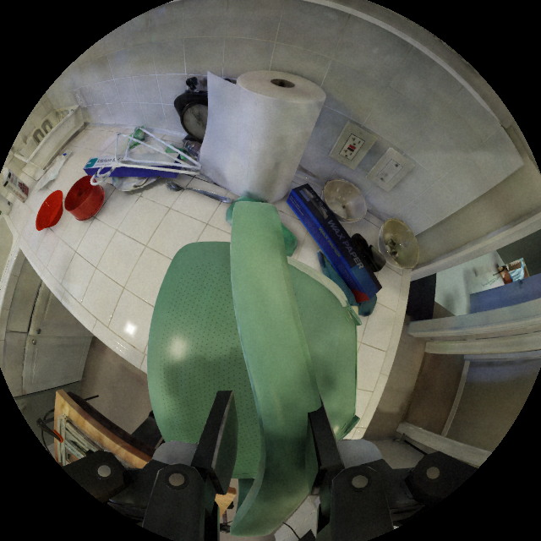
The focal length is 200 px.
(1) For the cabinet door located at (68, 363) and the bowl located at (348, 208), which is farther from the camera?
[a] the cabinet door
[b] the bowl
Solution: a
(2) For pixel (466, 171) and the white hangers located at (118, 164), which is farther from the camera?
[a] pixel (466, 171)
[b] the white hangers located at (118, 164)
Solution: b
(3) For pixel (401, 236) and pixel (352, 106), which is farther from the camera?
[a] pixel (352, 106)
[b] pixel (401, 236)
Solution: b
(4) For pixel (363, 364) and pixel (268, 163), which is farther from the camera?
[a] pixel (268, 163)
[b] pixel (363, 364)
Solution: b
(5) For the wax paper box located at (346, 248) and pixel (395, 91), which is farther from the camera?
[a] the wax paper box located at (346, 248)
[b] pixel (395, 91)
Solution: a
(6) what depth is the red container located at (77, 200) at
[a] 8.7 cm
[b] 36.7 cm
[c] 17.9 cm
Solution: b
